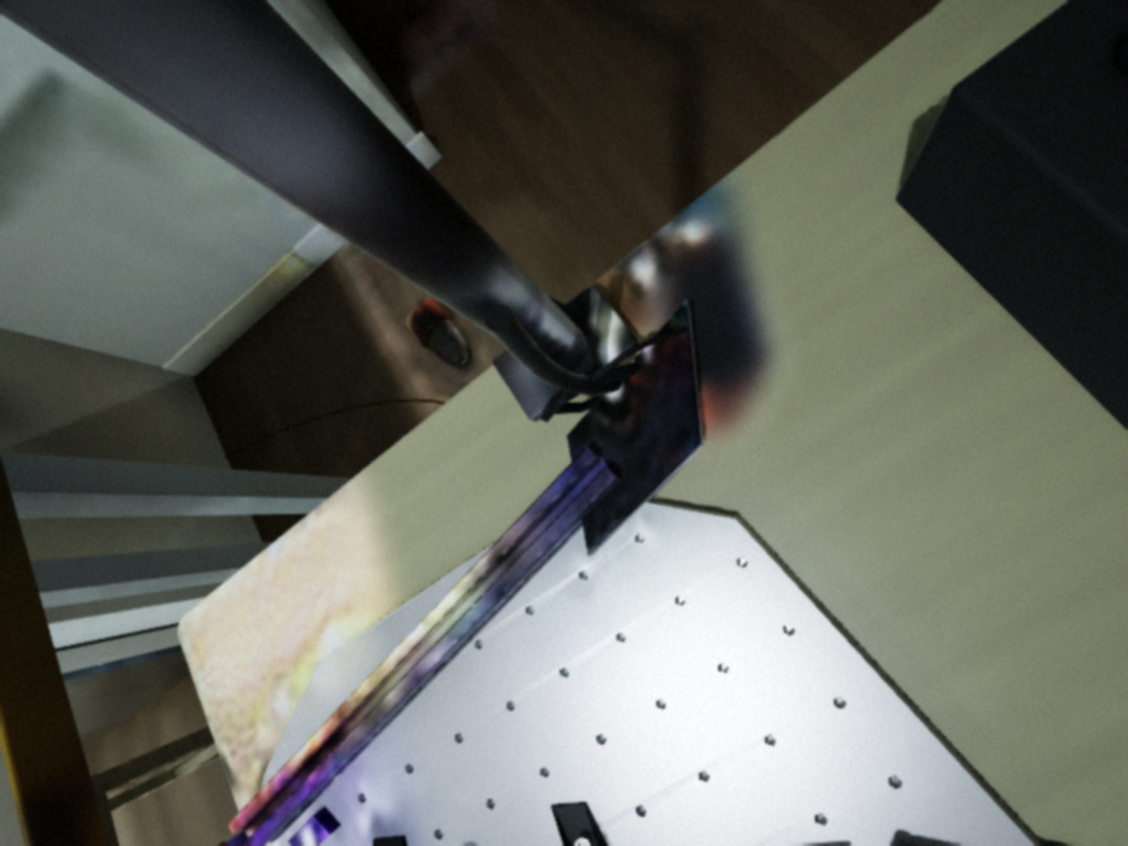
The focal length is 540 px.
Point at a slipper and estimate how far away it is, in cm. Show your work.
Position in the image: (428, 316)
Edge pixels: (415, 305), (466, 367)
Size in the image = √((466 − 415)² + (367 − 305)²) = 80 px
True size ≈ 20.5 cm
Depth = focal length × true size ÷ size in the image = 540 × 20.5 ÷ 80 = 138.4 cm
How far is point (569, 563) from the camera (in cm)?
32.2
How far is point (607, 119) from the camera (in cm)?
133.5
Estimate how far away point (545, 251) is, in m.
1.33
